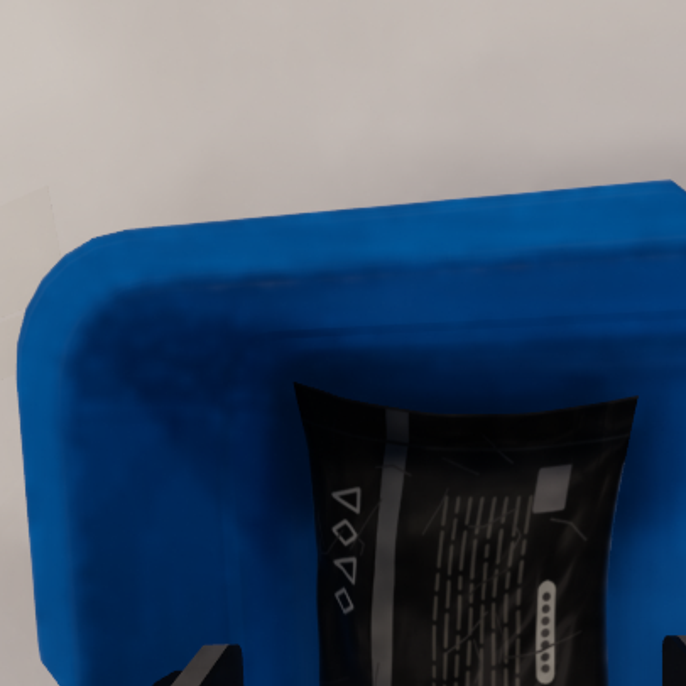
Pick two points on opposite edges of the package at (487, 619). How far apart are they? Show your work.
True span ≈ 6.9 cm
Edges: (318, 622), (606, 618)
Apparent span = √((606 - 318)² + (622 - 618)²) = 288 px
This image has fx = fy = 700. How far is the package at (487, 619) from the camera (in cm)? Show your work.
Distance = focal length · true span / apparent span = 700 · 6.9 / 288 = 16.8 cm
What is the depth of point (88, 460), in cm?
13.6
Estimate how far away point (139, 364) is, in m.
0.15
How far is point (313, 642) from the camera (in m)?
0.20
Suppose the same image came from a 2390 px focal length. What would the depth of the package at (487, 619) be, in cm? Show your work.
Distance = focal length · true span / apparent span = 2390 · 6.9 / 288 = 57.3 cm
